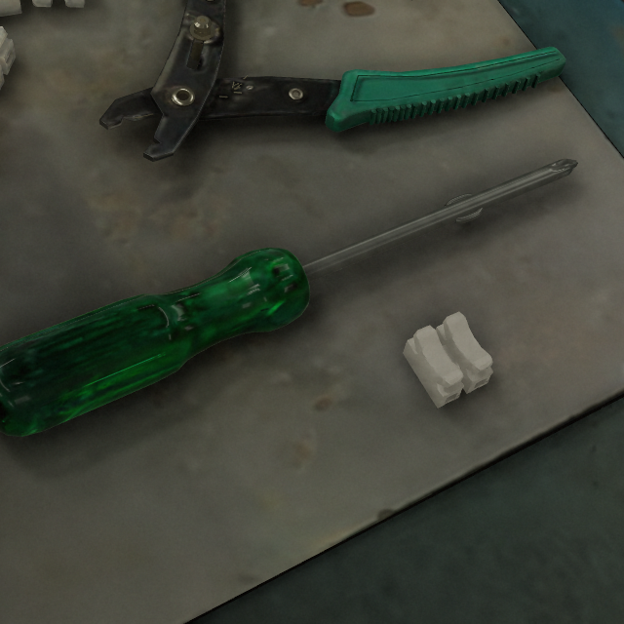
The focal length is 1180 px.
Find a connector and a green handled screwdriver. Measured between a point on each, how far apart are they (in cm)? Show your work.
Connector: at (442, 370), depth ≈ 32.0 cm
Green handled screwdriver: at (94, 345), depth ≈ 29.6 cm
Gap across the image ≈ 8.7 cm
Depth gap = 32.0 − 29.6 = 2.4 cm
Total distance = √(gap across the image² + depth gap²) = √(8.7² + 2.4²) = 9.0 cm
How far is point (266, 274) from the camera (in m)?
0.316
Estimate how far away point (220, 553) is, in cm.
29.8
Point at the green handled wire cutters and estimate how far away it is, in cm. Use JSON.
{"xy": [399, 95], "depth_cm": 36.5}
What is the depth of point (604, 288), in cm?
35.8
